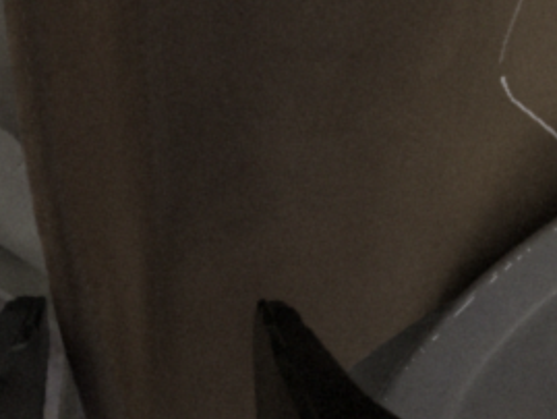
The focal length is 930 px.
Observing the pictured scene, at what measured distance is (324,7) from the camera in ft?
0.552

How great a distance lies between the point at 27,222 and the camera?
9.24 inches

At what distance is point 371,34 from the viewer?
184mm

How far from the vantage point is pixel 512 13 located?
210 millimetres

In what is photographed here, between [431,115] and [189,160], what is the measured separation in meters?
0.072

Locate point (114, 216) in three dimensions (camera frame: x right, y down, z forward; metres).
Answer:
(-0.025, 0.001, 0.140)

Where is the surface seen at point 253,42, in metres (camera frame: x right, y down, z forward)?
(-0.004, -0.029, 0.160)

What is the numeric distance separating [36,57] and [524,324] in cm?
17.7

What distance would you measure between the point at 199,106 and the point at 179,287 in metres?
0.038

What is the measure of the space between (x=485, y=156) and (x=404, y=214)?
0.027 meters

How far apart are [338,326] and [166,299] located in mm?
45

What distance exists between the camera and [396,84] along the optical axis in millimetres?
201

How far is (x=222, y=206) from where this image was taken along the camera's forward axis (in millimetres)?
182

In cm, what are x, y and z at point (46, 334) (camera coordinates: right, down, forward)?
(-3.6, 1.9, 14.3)

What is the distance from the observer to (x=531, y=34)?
21.4 cm

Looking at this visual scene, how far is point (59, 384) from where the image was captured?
0.281 metres

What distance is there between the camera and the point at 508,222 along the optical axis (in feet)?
0.748
